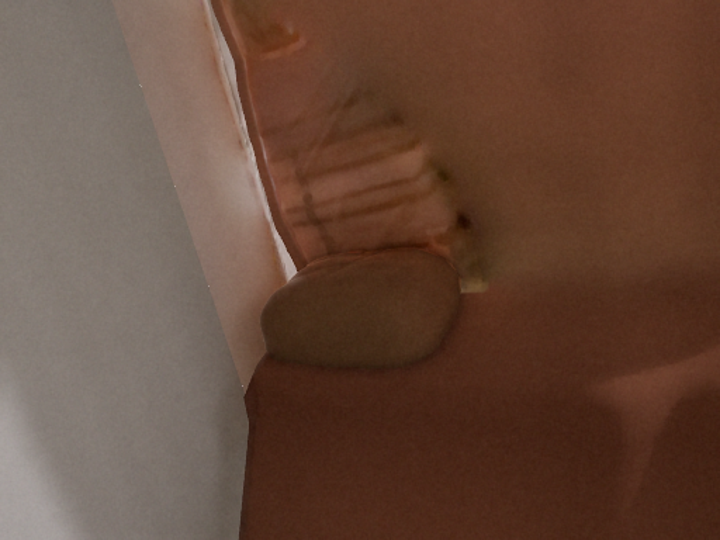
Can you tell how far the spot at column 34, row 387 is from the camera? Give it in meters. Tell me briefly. It's 0.453 meters away.
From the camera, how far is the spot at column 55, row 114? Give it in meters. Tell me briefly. 0.478 meters.
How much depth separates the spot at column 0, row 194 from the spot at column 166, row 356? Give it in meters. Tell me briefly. The spot at column 166, row 356 is 0.133 meters farther back.
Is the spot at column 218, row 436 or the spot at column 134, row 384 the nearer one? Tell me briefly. The spot at column 134, row 384 is closest.
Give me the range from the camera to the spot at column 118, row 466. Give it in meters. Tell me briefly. About 0.517 meters from the camera.
